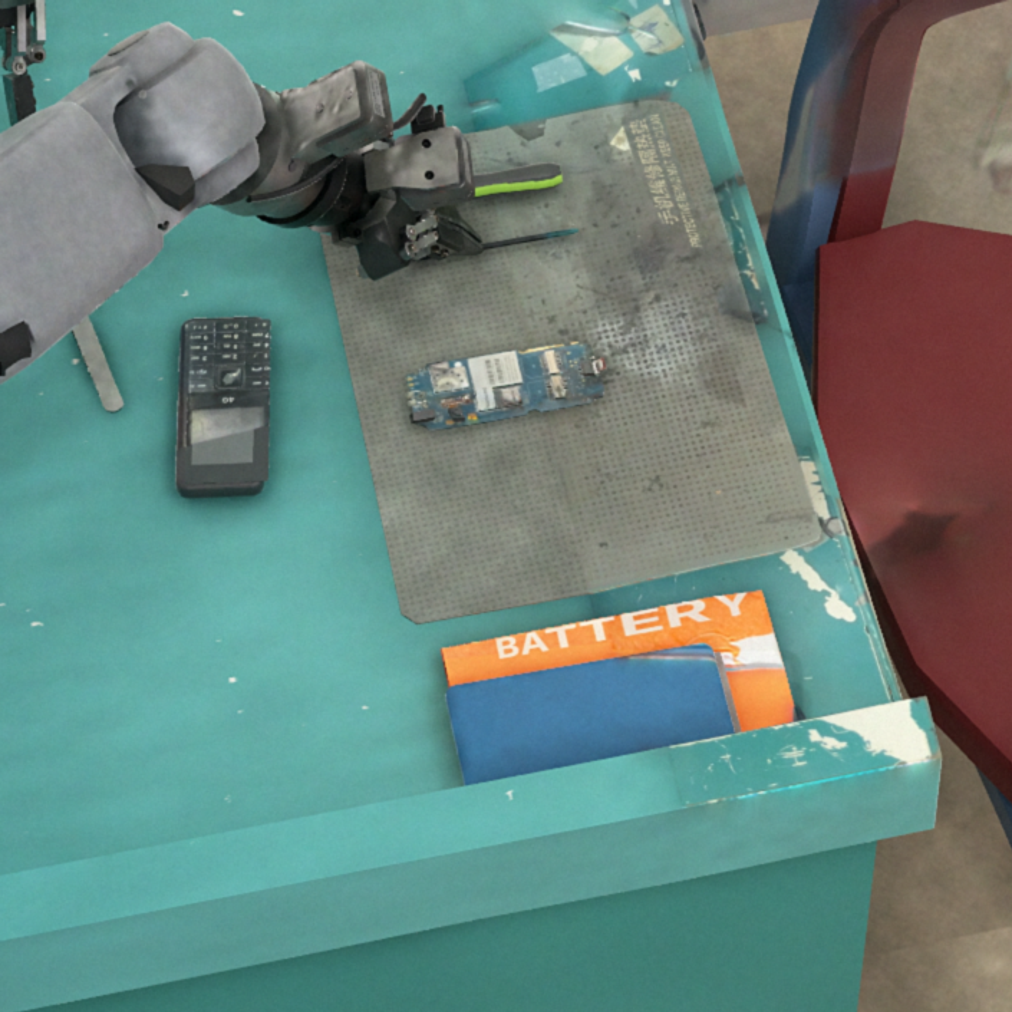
Does the black keypad phone located at [226, 383] surpass 0.1 ft in width? (yes/no)
yes
Okay, and how long is the blue circuit board located at [498, 383]? (in feet)
approx. 0.4 ft
Camera distance of the black keypad phone located at [226, 383]? (in feet)
approx. 7.5 ft
